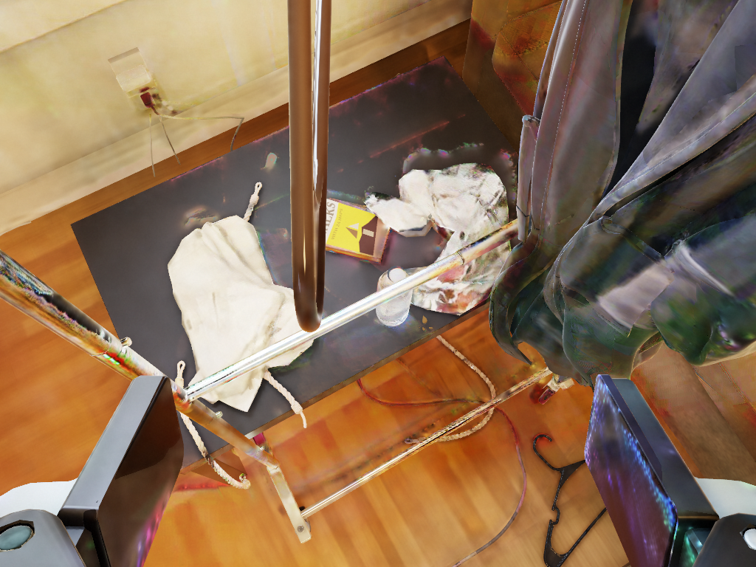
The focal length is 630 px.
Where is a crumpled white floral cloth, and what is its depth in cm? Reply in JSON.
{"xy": [429, 198], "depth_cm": 124.9}
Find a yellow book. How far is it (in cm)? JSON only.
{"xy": [367, 238], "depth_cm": 125.5}
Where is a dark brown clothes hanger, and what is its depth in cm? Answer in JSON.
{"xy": [308, 185], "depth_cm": 16.8}
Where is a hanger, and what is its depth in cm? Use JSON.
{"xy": [568, 469], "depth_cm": 154.9}
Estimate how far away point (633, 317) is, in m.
0.692
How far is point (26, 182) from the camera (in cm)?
166.9
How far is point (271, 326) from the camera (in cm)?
114.4
